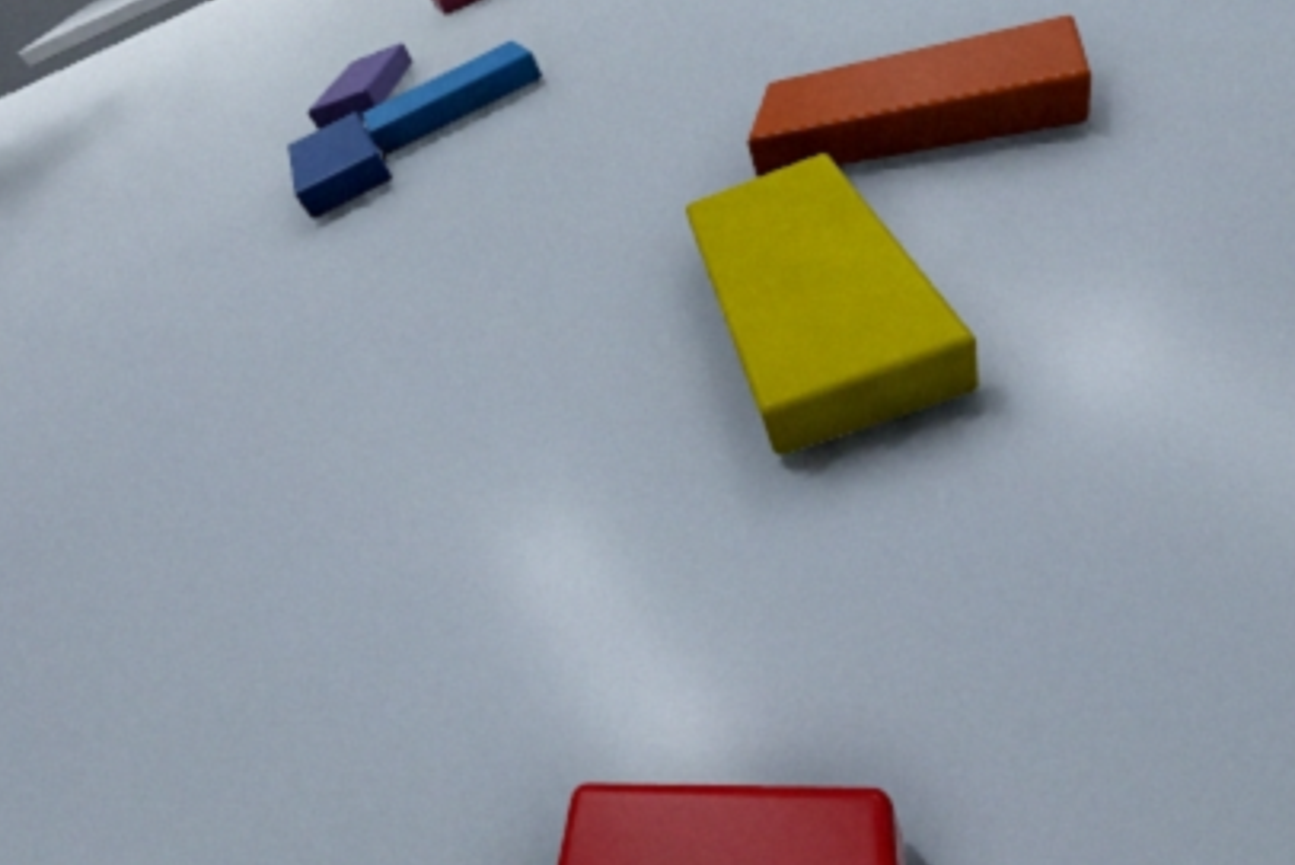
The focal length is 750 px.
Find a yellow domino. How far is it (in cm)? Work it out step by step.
Pixel: (862, 352)
Opposite edges: (730, 333), (918, 265)
Size in pixels = √((918 − 730)² + (333 − 265)²) = 200 px
Real size ≈ 1.9 cm
Depth = focal length × real size / size in pixels = 750 × 1.9 / 200 = 7.1 cm
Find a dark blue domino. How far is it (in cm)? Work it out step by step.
Pixel: (339, 170)
Opposite edges: (293, 185), (376, 144)
Size in pixels = √((376 − 293)² + (185 − 144)²) = 93 px
Real size ≈ 2.0 cm
Depth = focal length × real size / size in pixels = 750 × 2.0 / 93 = 16.1 cm
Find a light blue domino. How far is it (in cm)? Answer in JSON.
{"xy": [515, 62], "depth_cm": 17.9}
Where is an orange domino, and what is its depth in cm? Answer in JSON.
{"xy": [1054, 71], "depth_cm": 9.2}
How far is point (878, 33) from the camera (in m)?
0.138
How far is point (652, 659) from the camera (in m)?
0.060
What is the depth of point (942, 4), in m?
0.138
